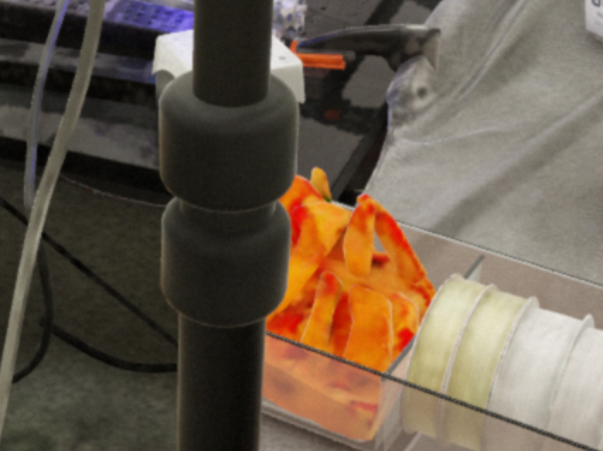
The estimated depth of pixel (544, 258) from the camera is 0.921 m.
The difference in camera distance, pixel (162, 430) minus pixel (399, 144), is 0.869 m.
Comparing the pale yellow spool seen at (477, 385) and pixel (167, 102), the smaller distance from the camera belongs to pixel (167, 102).
